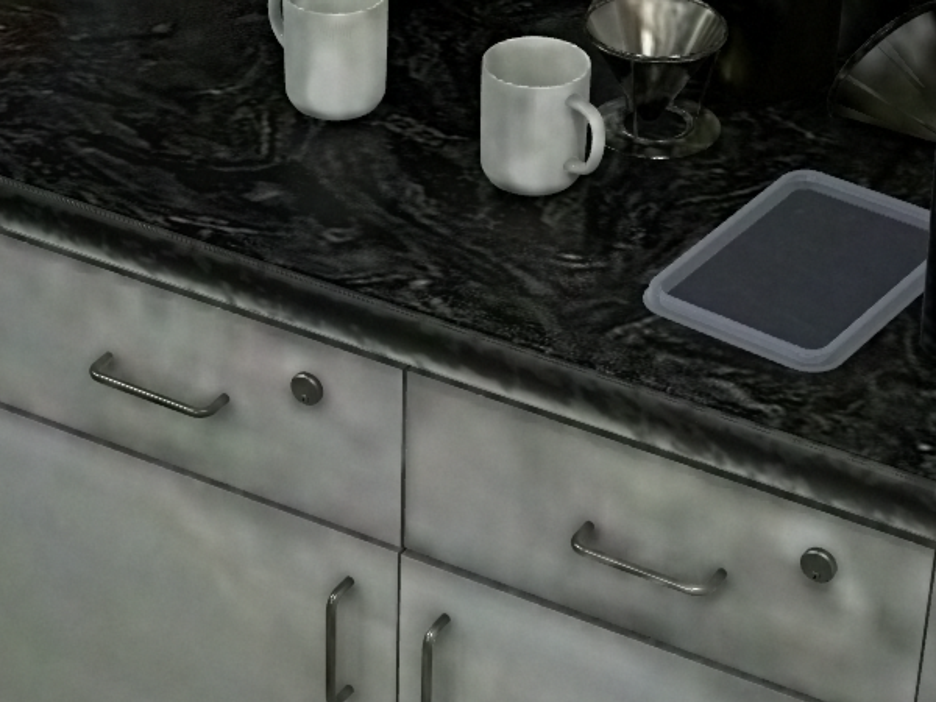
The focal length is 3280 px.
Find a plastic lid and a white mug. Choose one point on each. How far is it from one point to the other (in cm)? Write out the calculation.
Plastic lid: at (821, 241), depth ≈ 229.6 cm
White mug: at (529, 88), depth ≈ 228.6 cm
Offset across the image ≈ 23.0 cm
Depth offset = 229.6 - 228.6 = 1.0 cm
Distance = √(offset across the image² + depth offset²) = √(23.0² + 1.0²) = 23.0 cm
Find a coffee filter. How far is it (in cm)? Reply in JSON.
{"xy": [918, 95], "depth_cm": 236.2}
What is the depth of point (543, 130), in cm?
230.6
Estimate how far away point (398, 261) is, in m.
2.28
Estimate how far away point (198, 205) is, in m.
2.33
